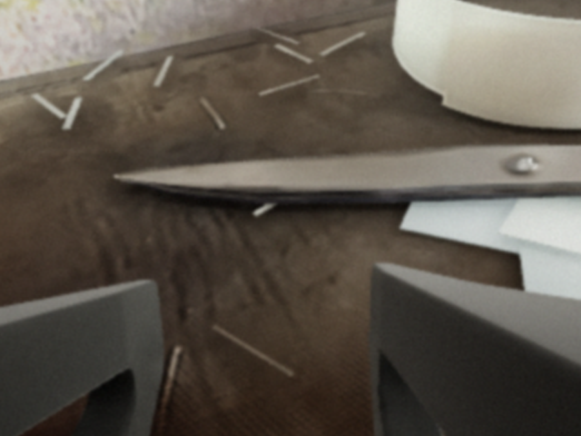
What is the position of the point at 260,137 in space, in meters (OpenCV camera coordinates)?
(-0.011, -0.029, 0.239)

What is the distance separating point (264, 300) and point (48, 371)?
11.5 centimetres

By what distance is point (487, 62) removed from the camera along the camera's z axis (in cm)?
22.6

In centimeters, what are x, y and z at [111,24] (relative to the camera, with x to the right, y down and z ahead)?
(-8.3, -9.0, 31.0)

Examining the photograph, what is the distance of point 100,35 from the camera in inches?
12.23

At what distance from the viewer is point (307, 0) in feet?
1.104

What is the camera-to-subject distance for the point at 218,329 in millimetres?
165

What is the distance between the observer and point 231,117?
25.3 cm

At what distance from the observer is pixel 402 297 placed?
0.206 feet

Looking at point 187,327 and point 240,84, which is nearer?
point 187,327

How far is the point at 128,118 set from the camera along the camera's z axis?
261mm

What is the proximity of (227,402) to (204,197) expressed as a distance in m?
0.076

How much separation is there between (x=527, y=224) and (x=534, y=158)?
0.083ft

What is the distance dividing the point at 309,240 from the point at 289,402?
0.055m

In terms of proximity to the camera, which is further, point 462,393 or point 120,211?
point 120,211

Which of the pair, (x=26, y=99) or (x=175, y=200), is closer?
(x=175, y=200)

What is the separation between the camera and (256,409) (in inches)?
5.87
